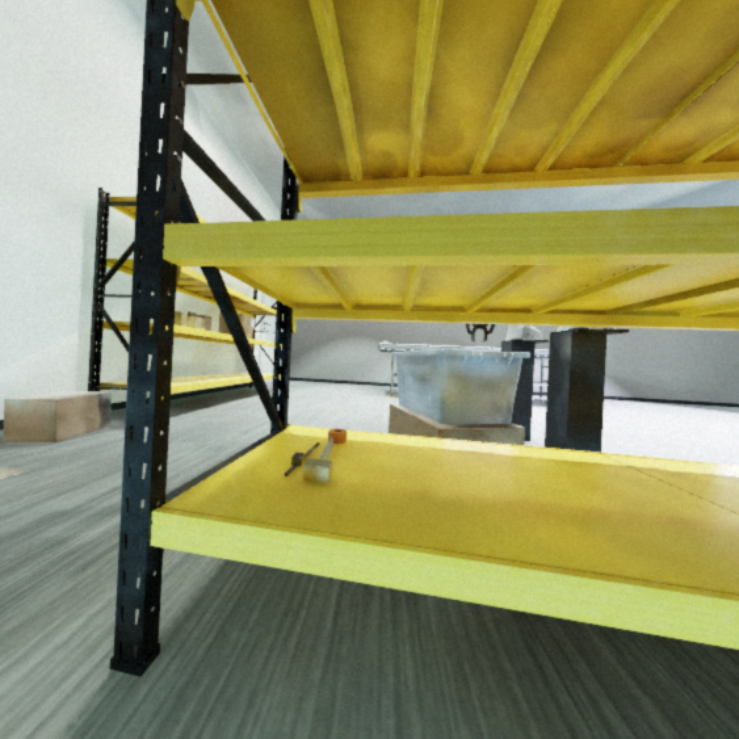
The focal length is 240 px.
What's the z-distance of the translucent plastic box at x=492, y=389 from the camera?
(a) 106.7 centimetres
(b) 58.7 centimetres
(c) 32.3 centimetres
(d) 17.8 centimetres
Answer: (a) 106.7 centimetres
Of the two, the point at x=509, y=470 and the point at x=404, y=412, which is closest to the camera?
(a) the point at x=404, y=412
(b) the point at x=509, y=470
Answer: (b) the point at x=509, y=470
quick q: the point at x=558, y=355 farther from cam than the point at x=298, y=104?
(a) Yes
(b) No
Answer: (a) Yes
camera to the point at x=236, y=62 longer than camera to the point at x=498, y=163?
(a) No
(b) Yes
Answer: (a) No
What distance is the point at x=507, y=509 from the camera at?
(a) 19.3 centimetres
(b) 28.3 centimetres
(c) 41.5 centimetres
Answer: (c) 41.5 centimetres
